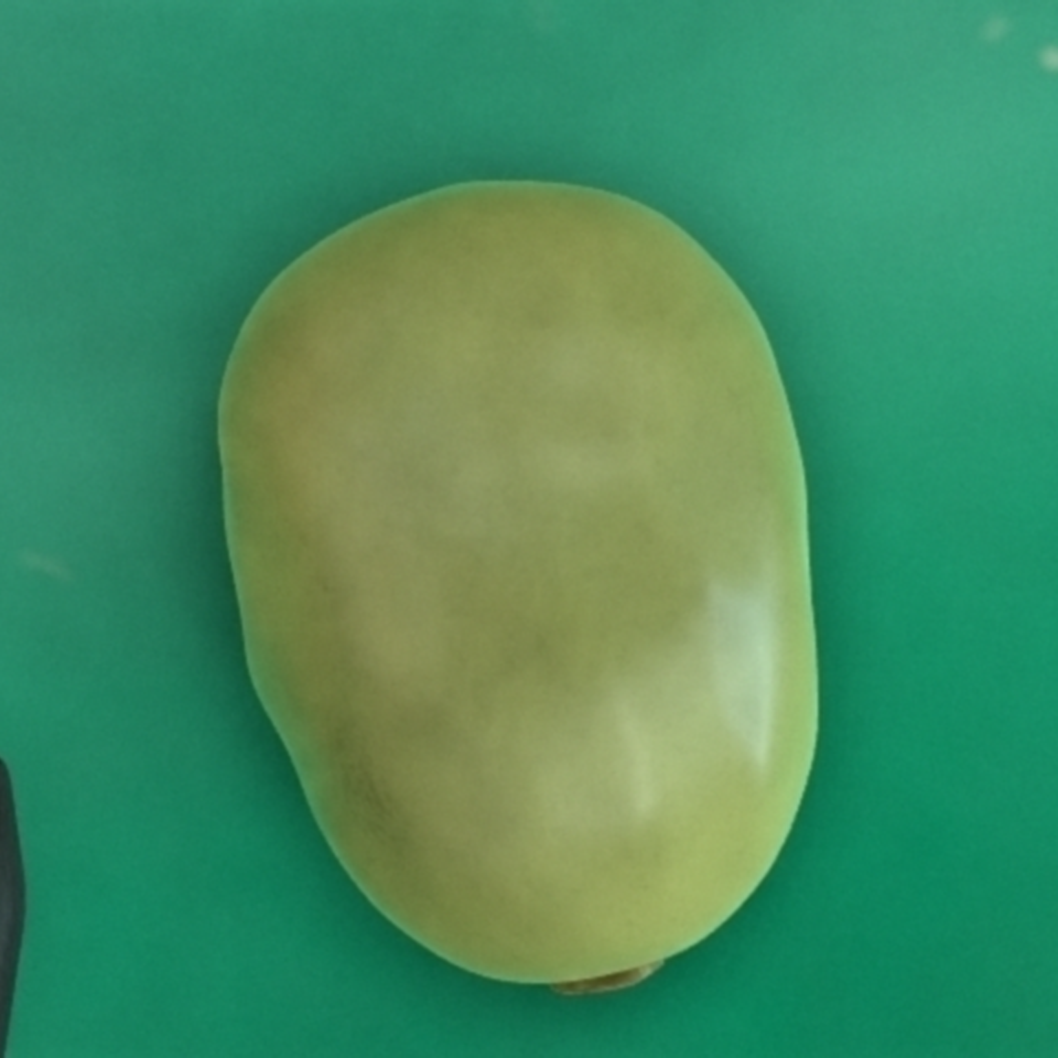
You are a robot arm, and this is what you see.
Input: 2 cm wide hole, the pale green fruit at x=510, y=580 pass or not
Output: no
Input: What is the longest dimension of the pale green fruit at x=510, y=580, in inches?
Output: approximately 2.3 in
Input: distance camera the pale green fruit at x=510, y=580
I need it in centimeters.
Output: approximately 12.4 cm
